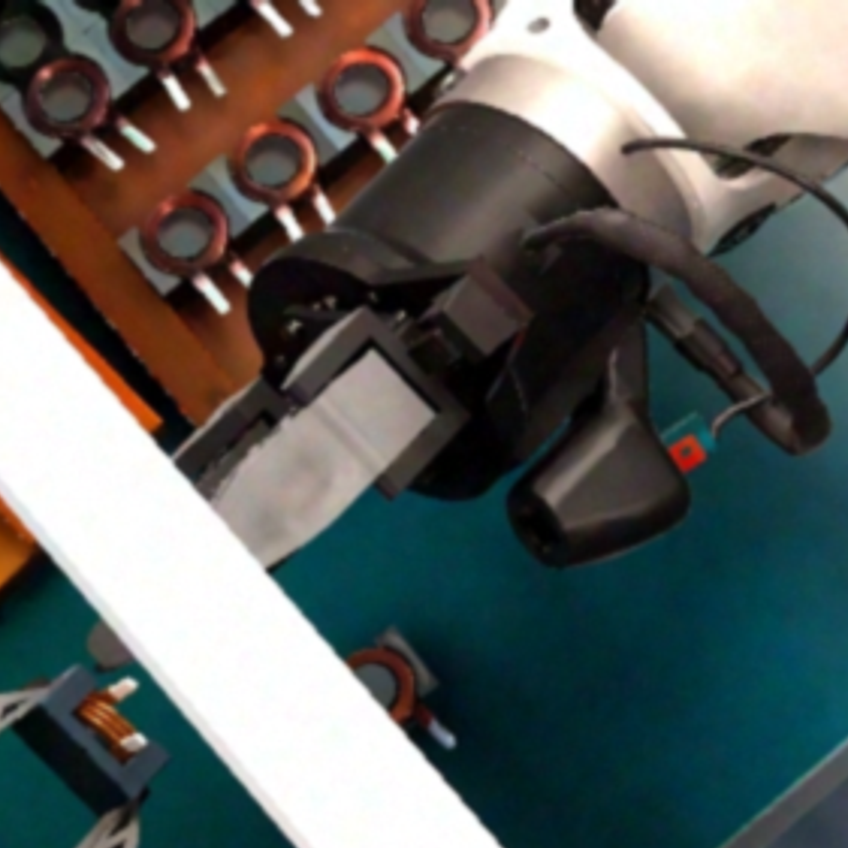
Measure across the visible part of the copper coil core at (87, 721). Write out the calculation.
Physical size ≈ 3.3 cm
Opposite edges: (51, 685), (147, 781)
Size in the image = sqrt((147 - 51)^2 + (781 - 685)^2) = 136 px
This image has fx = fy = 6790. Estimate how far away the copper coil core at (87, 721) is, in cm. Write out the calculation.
Distance = focal length * physical size / size in the image = 6790 * 3.3 / 136 = 164.8 cm
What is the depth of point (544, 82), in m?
1.728
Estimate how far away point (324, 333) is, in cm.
169.2
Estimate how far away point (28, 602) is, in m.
1.940
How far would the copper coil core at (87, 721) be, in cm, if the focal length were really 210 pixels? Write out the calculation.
Distance = focal length * physical size / size in the image = 210 * 3.3 / 136 = 5.1 cm
